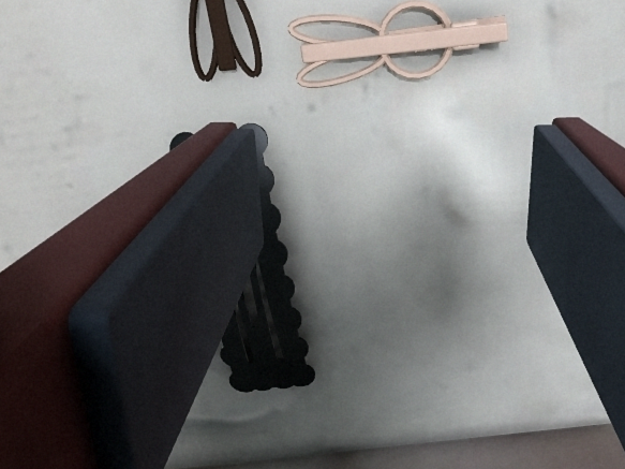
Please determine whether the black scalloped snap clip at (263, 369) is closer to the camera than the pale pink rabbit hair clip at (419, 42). No.
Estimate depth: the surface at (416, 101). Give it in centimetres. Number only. 18.4
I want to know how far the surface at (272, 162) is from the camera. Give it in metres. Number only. 0.195
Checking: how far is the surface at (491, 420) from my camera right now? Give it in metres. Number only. 0.220
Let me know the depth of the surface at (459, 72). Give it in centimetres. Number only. 17.9
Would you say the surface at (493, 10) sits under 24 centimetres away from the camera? Yes.
